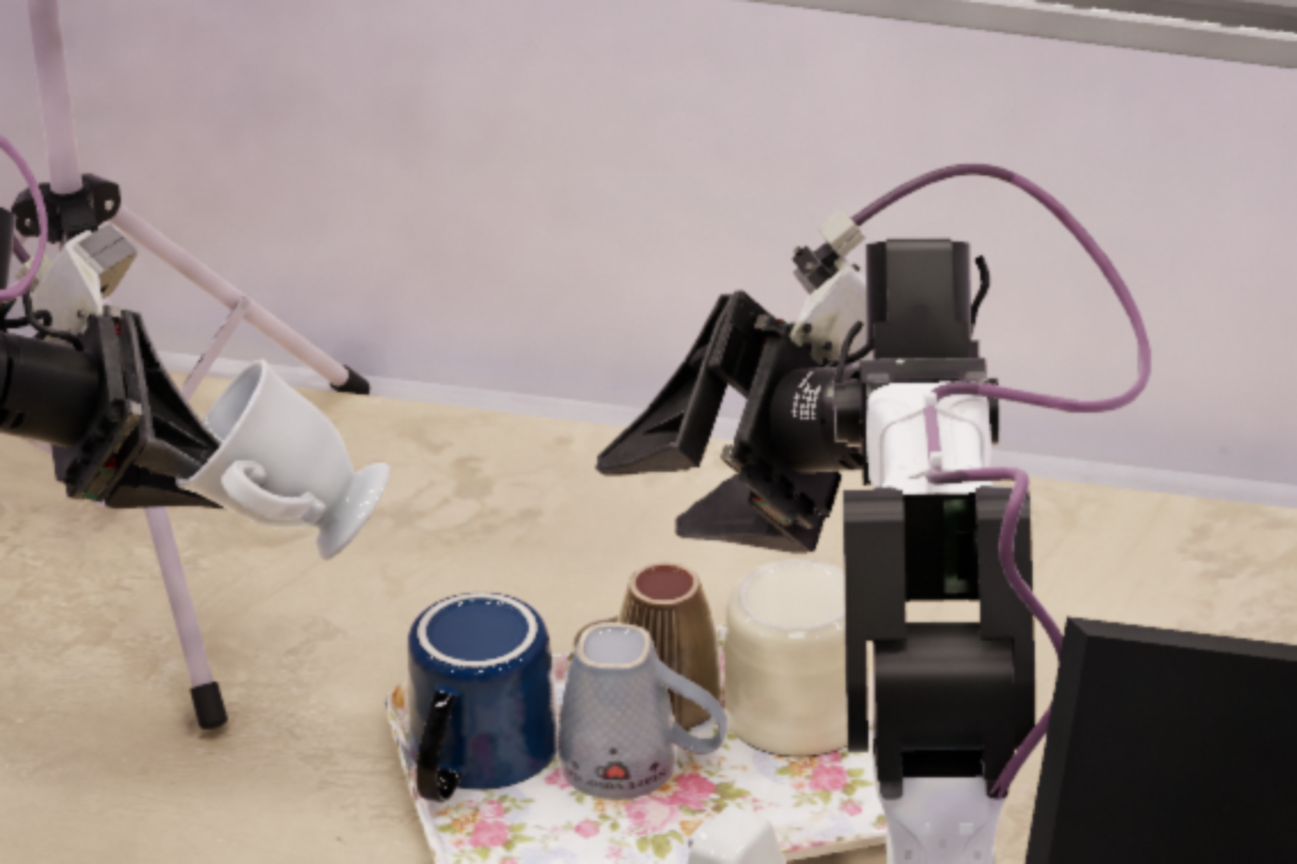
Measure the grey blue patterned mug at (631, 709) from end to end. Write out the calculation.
Actual size ~ 9.3 cm
Edges: (564, 777), (671, 670)
Size in pixels = sqrt((671 - 564)**2 + (777 - 670)**2) = 151 px
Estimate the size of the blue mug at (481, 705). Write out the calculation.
Actual size ~ 11.7 cm
Edges: (477, 593), (485, 790)
Size in pixels = sqrt((485 - 477)**2 + (790 - 593)**2) = 197 px
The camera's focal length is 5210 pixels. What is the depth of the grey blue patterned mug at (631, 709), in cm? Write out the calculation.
Depth = focal length * actual size / size in pixels = 5210 * 9.3 / 151 = 320.9 cm
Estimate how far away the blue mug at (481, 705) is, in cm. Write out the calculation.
Depth = focal length * actual size / size in pixels = 5210 * 11.7 / 197 = 309.4 cm
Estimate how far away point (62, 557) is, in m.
3.274
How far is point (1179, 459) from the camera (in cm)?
332.3
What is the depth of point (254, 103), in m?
3.347
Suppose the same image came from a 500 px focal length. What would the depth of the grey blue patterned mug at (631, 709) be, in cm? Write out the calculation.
Depth = focal length * actual size / size in pixels = 500 * 9.3 / 151 = 30.8 cm
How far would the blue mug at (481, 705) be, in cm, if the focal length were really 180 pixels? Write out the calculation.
Depth = focal length * actual size / size in pixels = 180 * 11.7 / 197 = 10.7 cm
